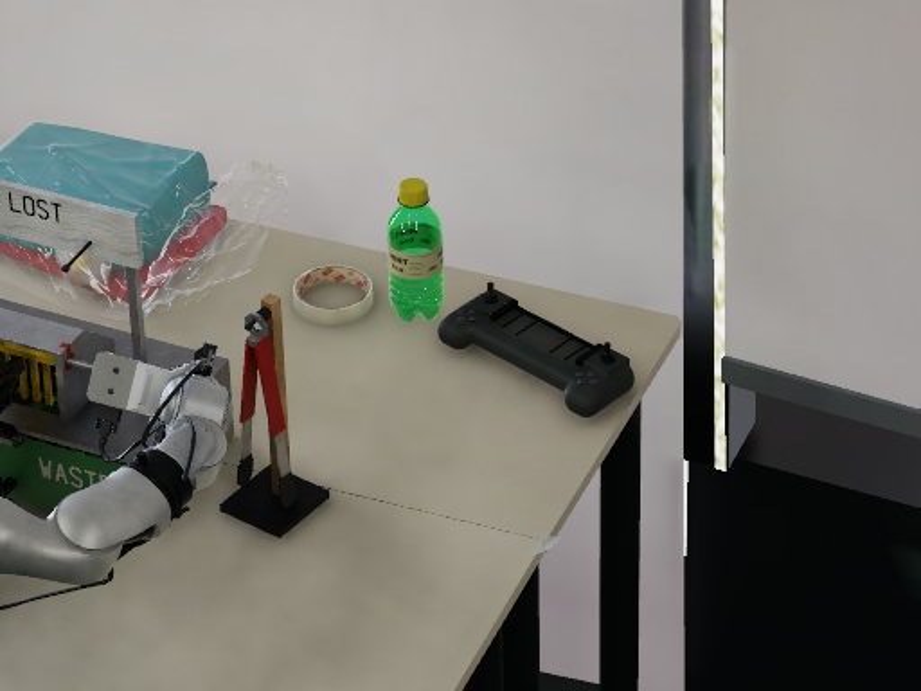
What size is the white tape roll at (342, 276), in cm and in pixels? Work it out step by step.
Physical size ≈ 8.4 cm
Opposite edges: (293, 294), (372, 294)
Size in pixels = 372 - 293 = 79 px
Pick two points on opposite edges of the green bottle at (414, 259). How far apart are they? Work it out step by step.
Physical size ≈ 6.0 cm
Opposite edges: (387, 259), (444, 259)
Size in pixels = 444 - 387 = 57 px
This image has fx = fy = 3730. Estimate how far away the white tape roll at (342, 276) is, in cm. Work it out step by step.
Distance = focal length * physical size / size in pixels = 3730 * 8.4 / 79 = 396.6 cm
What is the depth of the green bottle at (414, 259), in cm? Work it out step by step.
Distance = focal length * physical size / size in pixels = 3730 * 6.0 / 57 = 392.6 cm
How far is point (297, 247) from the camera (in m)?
4.070
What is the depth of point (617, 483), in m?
4.013
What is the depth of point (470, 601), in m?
3.577
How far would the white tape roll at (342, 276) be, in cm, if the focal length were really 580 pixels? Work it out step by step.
Distance = focal length * physical size / size in pixels = 580 * 8.4 / 79 = 61.7 cm
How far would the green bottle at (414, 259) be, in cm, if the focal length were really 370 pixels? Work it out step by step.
Distance = focal length * physical size / size in pixels = 370 * 6.0 / 57 = 38.9 cm
